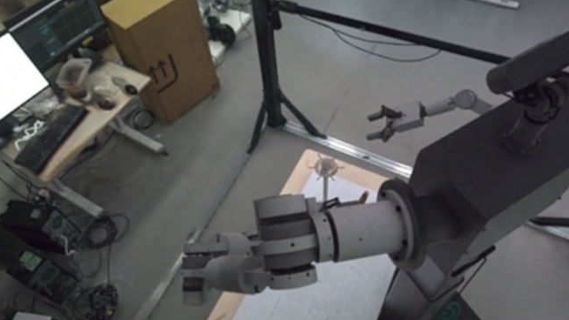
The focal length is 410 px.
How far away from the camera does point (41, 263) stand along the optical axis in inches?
82.05

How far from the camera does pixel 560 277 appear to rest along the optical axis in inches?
87.63

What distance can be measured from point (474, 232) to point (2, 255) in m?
2.273

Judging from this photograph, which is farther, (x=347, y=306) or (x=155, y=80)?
(x=155, y=80)

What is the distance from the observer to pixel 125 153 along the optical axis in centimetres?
289.5

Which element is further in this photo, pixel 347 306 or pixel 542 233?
pixel 542 233

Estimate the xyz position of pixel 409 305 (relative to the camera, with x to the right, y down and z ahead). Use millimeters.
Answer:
(415, 482, 1372)

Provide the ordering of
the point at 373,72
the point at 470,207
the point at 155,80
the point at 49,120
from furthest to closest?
1. the point at 373,72
2. the point at 155,80
3. the point at 49,120
4. the point at 470,207

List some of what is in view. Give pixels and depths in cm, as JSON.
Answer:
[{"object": "utensil stand", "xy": [328, 164], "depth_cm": 146.6}, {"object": "tall carton", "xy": [138, 26], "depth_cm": 238.9}]

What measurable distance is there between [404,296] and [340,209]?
2.651 ft

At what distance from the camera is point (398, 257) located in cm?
73.5

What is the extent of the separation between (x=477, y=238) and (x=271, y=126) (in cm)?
227.0

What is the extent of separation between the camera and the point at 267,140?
288.0 centimetres

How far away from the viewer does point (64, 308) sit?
229.6 centimetres

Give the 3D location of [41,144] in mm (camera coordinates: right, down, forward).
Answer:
(-1241, -79, 2129)

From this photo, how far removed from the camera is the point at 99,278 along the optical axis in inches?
93.93

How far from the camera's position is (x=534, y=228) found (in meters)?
2.393

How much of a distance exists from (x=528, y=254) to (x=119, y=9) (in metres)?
2.736
